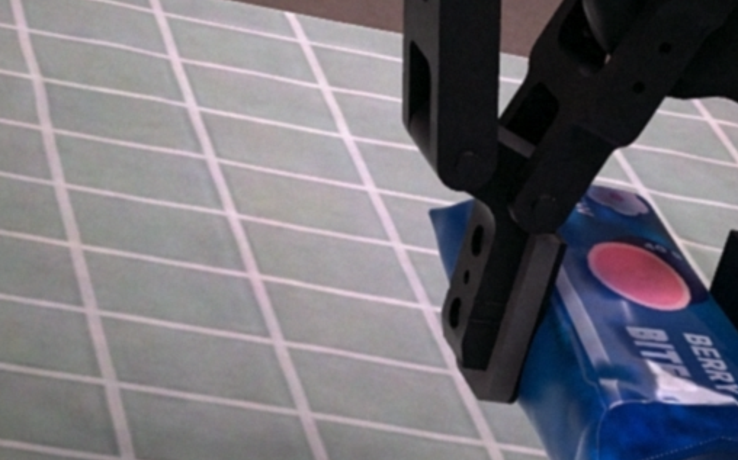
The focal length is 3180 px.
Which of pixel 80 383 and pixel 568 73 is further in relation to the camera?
pixel 80 383

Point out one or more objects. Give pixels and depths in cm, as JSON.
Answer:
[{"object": "blue pouch", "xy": [686, 396], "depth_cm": 59.9}]

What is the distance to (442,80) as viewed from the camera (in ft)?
1.94

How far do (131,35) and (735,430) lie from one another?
40.4 cm

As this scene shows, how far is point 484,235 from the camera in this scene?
24.61 inches

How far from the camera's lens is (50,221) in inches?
31.96

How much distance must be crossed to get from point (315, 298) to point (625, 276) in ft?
0.62

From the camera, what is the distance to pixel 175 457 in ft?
2.32

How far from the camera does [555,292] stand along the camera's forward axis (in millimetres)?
625

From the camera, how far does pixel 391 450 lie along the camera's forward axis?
740 millimetres

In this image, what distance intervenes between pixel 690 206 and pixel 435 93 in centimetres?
37.0

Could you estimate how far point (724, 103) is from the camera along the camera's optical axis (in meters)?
1.06

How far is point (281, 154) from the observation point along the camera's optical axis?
902mm

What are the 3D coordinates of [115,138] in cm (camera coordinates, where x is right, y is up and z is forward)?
(-7.0, 2.5, 87.8)

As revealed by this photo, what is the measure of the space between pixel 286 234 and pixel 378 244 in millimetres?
27

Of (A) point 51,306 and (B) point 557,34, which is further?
(A) point 51,306

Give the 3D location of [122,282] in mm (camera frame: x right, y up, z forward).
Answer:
(-61, -13, 789)

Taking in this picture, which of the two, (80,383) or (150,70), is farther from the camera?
(150,70)
